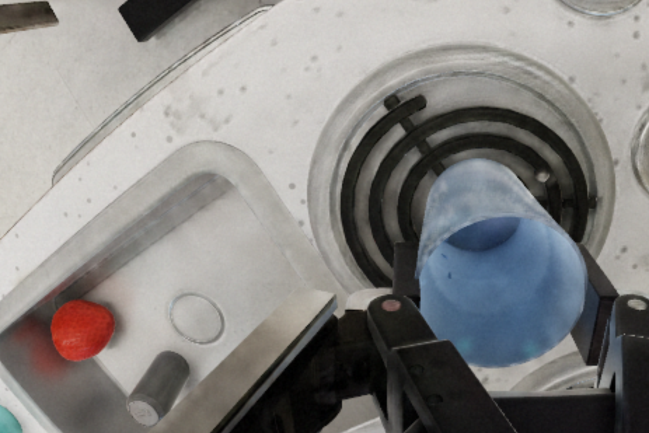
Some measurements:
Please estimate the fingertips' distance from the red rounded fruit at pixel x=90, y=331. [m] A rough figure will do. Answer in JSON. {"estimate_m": 0.28}
